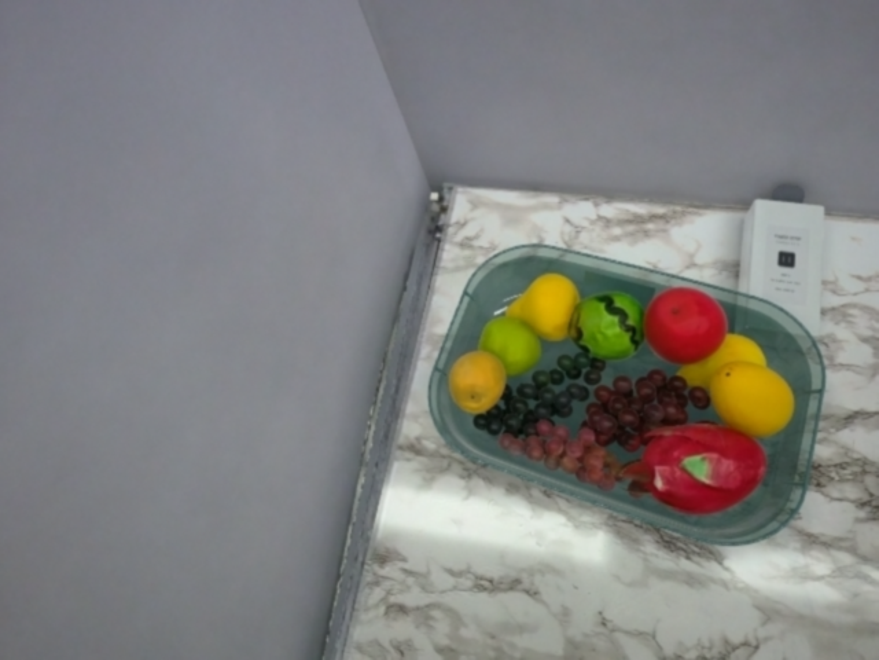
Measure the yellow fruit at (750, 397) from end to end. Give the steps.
True span: about 8.1 cm
Opposite edges: (711, 380), (792, 416)
Span in the image = sqrt((792 - 711)^2 + (416 - 380)^2) = 89 px
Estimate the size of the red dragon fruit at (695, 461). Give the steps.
True span: about 9.5 cm
Opposite edges: (679, 512), (709, 420)
Span in the image = sqrt((709 - 679)^2 + (512 - 420)^2) = 97 px
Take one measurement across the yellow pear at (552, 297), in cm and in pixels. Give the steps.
True span: about 6.7 cm
Opposite edges: (533, 329), (565, 277)
Span in the image = sqrt((565 - 533)^2 + (329 - 277)^2) = 61 px
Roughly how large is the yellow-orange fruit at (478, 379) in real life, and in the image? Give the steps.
True span: about 6.3 cm
Opposite edges: (456, 402), (498, 360)
Span in the image = sqrt((498 - 456)^2 + (402 - 360)^2) = 59 px
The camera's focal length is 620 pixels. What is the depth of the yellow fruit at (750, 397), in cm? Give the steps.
Depth = focal length * true span / span in the image = 620 * 8.1 / 89 = 56.4 cm
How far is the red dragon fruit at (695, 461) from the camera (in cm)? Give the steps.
Depth = focal length * true span / span in the image = 620 * 9.5 / 97 = 60.7 cm
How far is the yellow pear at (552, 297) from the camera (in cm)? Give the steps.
Depth = focal length * true span / span in the image = 620 * 6.7 / 61 = 68.1 cm
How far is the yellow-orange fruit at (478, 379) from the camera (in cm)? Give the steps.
Depth = focal length * true span / span in the image = 620 * 6.3 / 59 = 66.2 cm
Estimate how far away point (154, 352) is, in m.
0.38
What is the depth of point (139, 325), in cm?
36.6
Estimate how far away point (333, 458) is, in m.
0.68
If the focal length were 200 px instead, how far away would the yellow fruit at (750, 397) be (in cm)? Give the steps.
Depth = focal length * true span / span in the image = 200 * 8.1 / 89 = 18.2 cm
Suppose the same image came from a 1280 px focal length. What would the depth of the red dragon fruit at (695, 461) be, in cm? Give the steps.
Depth = focal length * true span / span in the image = 1280 * 9.5 / 97 = 125.4 cm
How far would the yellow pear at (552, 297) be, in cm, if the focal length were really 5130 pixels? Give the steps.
Depth = focal length * true span / span in the image = 5130 * 6.7 / 61 = 563.5 cm
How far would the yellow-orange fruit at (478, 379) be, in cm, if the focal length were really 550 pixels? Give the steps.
Depth = focal length * true span / span in the image = 550 * 6.3 / 59 = 58.7 cm
